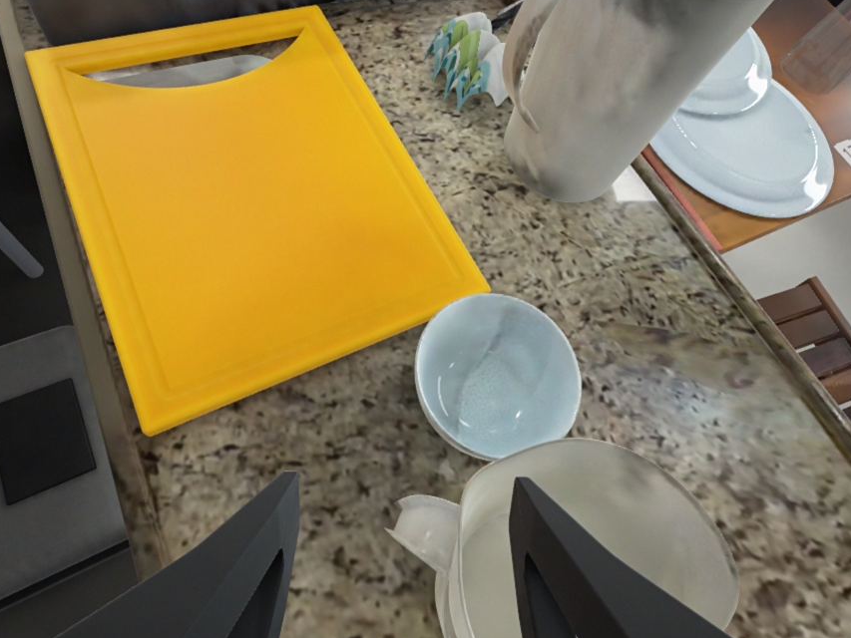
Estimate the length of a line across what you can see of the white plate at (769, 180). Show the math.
Actual size: about 15.8 cm
Edges: (714, 114), (810, 210)
Size in the image = sqrt((810 - 714)^2 + (210 - 114)^2) = 136 px
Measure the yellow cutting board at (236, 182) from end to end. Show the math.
Actual size: about 29.9 cm
Edges: (84, 246), (388, 119)
Size in the image = sqrt((388 - 84)^2 + (246 - 119)^2) = 329 px
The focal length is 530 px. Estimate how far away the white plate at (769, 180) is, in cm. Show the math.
Distance from the camera = focal length * actual size / size in the image = 530 * 15.8 / 136 = 61.6 cm
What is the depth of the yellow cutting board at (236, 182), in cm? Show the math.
Distance from the camera = focal length * actual size / size in the image = 530 * 29.9 / 329 = 48.2 cm
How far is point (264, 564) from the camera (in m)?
0.09
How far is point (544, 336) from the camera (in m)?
0.42
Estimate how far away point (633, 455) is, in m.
0.28
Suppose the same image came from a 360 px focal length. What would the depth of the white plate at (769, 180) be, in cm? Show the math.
Distance from the camera = focal length * actual size / size in the image = 360 * 15.8 / 136 = 41.8 cm
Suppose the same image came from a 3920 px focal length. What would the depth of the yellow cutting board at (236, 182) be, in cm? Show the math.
Distance from the camera = focal length * actual size / size in the image = 3920 * 29.9 / 329 = 356.3 cm
